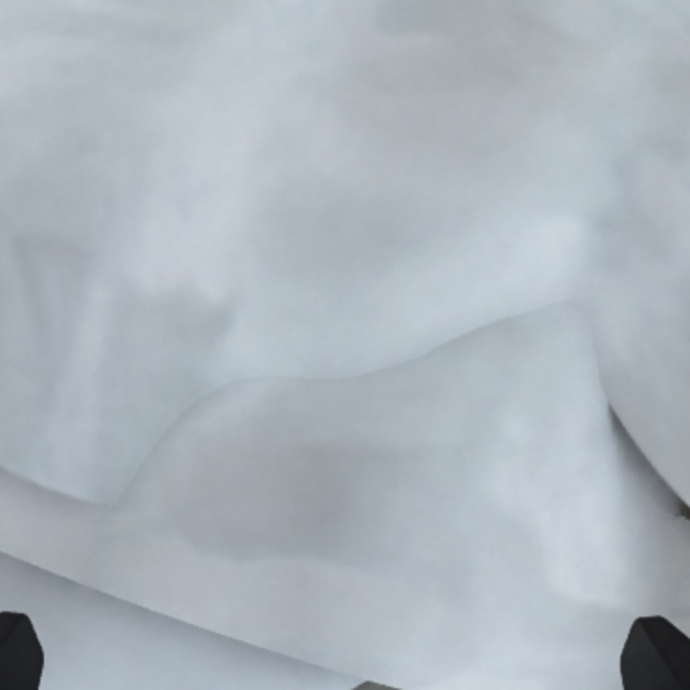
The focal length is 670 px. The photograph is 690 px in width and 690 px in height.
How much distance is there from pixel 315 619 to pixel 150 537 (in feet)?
0.147

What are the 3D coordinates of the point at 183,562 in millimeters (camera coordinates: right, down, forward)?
(-39, 52, 151)

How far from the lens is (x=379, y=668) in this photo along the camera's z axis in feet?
0.489

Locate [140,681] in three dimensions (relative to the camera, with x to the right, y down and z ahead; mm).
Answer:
(-55, 88, 155)

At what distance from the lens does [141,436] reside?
15.3 centimetres

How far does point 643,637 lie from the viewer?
0.078 m

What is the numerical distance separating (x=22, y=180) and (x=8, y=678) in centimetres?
11.6

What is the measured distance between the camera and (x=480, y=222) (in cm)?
14.5

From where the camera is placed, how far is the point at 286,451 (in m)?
0.153

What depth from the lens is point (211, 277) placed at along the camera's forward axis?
150mm

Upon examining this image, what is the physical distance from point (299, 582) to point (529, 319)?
84 mm

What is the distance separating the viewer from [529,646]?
0.150 metres

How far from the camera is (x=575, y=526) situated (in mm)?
153

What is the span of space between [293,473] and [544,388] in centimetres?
6.3

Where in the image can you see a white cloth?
(447, 220)
